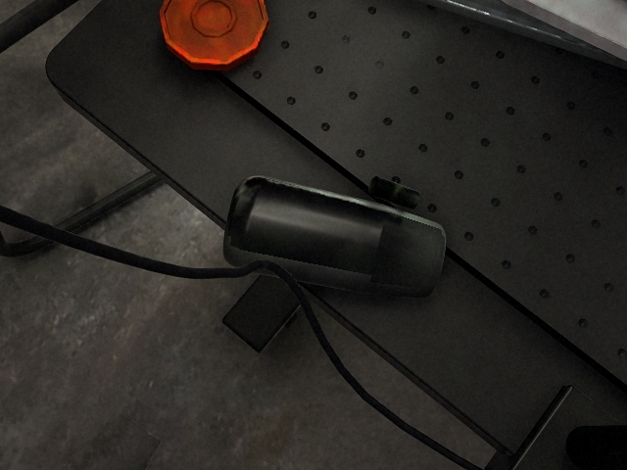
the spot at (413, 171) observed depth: 42.2 centimetres
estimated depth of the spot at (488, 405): 40.3 centimetres
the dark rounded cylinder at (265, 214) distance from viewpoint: 37.2 centimetres
